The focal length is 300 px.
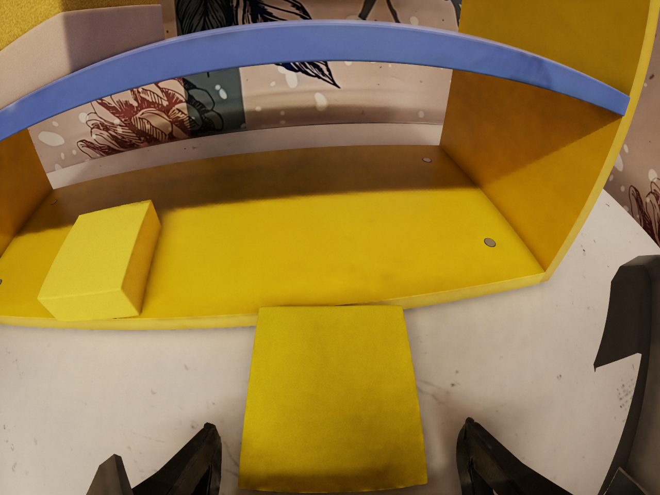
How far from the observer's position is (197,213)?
0.722ft

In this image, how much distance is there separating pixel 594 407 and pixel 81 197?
474 mm

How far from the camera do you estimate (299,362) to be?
0.392 feet

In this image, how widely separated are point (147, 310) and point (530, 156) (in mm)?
275

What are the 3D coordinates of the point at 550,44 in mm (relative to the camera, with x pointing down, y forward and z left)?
(-134, 129, -145)

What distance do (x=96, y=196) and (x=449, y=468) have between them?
1.195 feet

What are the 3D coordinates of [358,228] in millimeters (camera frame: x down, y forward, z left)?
(-13, 208, -20)

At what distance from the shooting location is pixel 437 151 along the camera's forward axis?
30.6 cm

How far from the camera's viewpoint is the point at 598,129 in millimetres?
114

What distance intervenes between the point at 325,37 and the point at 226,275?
0.468 ft

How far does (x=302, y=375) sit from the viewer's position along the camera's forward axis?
11.5 centimetres

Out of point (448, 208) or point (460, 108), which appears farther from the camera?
point (460, 108)

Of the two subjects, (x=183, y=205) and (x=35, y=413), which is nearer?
(x=35, y=413)

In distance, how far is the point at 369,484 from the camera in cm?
8.3

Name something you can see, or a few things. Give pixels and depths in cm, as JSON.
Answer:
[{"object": "bright yellow cleaning sponge", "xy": [300, 409], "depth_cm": 10.4}]

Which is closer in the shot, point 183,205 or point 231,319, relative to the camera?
point 231,319

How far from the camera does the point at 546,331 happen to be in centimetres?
15.8

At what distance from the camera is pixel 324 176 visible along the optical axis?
259mm
